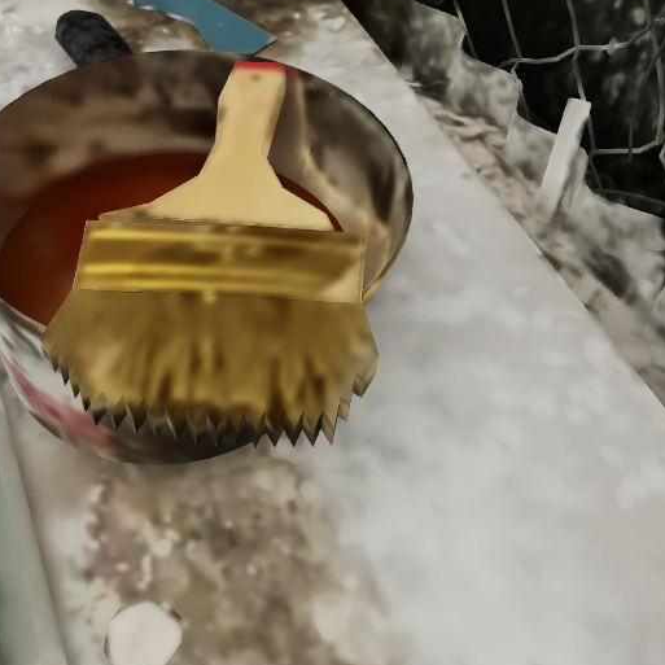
From the lens, the paint brush at 233,316 is about 27.1 centimeters away.
Measured from the camera, the spot at 58,320 is 26.6 centimeters away.
In this photo, of the spot at 145,79 and the spot at 157,440, the one closer to the camera is the spot at 157,440.
Depth comparison of the spot at 48,332 and the spot at 248,69: the farther is the spot at 248,69.
